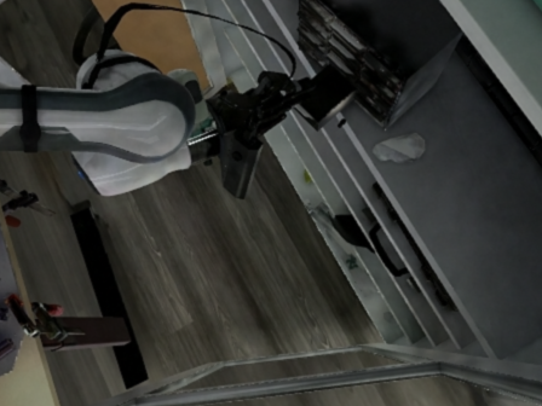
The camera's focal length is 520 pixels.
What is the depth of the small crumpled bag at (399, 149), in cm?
91.5
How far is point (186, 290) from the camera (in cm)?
193.3
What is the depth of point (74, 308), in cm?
190.5
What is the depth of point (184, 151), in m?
0.68
